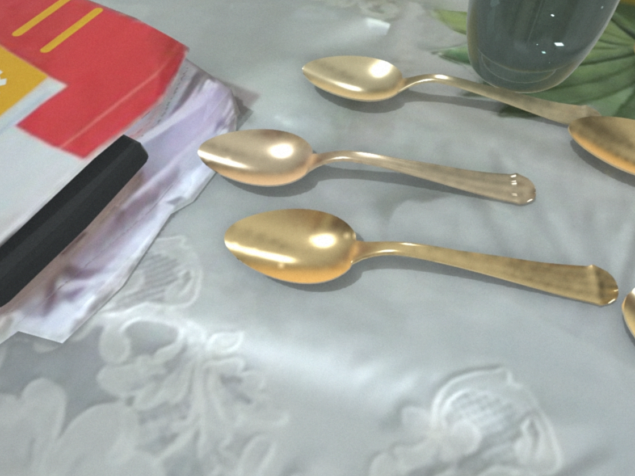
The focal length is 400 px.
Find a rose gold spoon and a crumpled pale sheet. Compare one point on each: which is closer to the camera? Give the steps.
Rose gold spoon: pixel (252, 164), depth: about 19.6 cm
Crumpled pale sheet: pixel (51, 318), depth: about 15.9 cm
Compare the depths: 15.9 < 19.6
Closer to the camera: crumpled pale sheet
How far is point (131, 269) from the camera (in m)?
0.171
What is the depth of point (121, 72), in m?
0.187
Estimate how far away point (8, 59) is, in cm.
19.9
